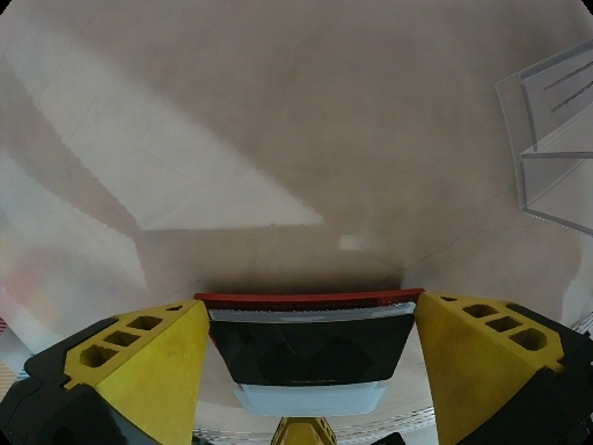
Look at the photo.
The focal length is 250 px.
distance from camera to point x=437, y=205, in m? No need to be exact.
approximately 0.08 meters

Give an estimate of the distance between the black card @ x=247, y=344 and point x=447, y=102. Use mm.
approximately 122 millimeters

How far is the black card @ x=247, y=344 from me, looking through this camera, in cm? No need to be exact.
approximately 10 centimeters

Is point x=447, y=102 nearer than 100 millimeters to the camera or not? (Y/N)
Y

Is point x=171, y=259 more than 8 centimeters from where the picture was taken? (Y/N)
Y

